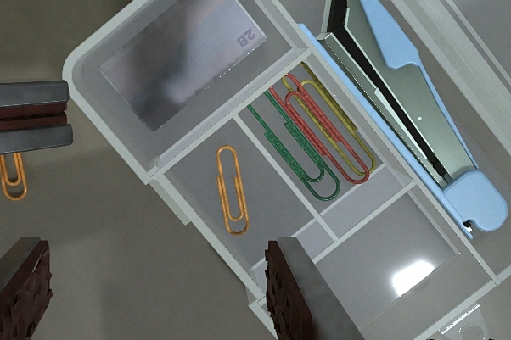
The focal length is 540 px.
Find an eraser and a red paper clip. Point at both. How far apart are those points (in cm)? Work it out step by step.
Eraser: pixel (198, 24), depth ≈ 17.7 cm
Red paper clip: pixel (317, 145), depth ≈ 18.9 cm
Difference across the image ≈ 5.8 cm
Depth difference = 18.9 − 17.7 = 1.2 cm
Straight-line distance = √(difference across the image² + depth difference²) = √(5.8² + 1.2²) = 5.9 cm
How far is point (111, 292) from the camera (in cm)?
19.8
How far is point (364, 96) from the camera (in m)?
0.177
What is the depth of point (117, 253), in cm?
19.6
